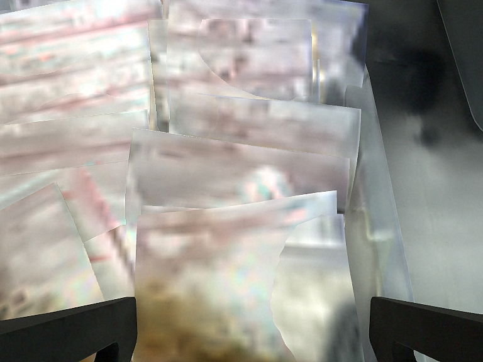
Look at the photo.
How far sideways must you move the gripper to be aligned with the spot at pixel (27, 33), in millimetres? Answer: Left: 97 mm.
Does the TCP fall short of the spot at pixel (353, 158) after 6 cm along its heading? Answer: No.
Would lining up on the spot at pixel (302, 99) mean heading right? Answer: Yes.
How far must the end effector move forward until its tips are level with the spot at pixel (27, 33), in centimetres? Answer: 5.4 cm.
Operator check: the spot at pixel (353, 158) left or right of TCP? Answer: Right.
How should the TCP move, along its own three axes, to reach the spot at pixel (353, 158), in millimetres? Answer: Right: 40 mm / up: 48 mm / forward: 32 mm.
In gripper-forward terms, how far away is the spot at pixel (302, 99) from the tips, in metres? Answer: 0.049 m.
